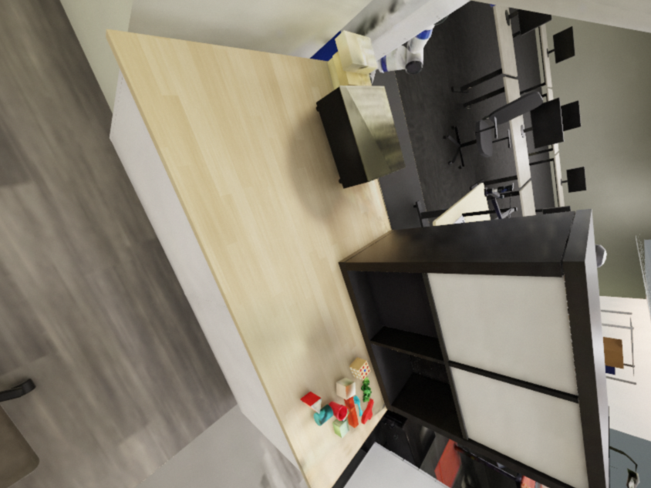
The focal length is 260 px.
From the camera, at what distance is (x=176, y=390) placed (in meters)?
1.483

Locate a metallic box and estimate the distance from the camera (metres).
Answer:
[376,162], 0.989 metres

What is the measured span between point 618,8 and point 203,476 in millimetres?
2411

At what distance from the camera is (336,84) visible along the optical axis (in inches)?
43.49

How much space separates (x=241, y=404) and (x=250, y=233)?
1.097 meters

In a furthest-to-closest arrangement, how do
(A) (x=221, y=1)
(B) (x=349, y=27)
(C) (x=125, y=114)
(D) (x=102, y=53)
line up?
(B) (x=349, y=27) → (D) (x=102, y=53) → (C) (x=125, y=114) → (A) (x=221, y=1)

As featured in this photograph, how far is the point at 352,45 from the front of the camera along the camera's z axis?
3.246 feet

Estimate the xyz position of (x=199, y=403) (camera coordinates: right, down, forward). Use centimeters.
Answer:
(-68.7, 88.9, 154.8)

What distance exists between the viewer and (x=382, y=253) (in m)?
0.998

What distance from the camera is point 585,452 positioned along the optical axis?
24.47 inches

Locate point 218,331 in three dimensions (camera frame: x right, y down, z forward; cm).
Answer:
(-44.9, 37.6, 118.8)

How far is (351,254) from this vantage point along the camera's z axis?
1.114 m

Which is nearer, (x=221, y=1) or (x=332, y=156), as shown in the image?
(x=221, y=1)

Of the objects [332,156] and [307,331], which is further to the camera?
[332,156]

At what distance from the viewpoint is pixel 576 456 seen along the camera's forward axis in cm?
65.4

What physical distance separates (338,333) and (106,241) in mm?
1162

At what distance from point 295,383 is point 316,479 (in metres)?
0.383

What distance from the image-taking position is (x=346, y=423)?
3.365ft

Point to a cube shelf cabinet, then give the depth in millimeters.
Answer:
(544, 368), 630 millimeters
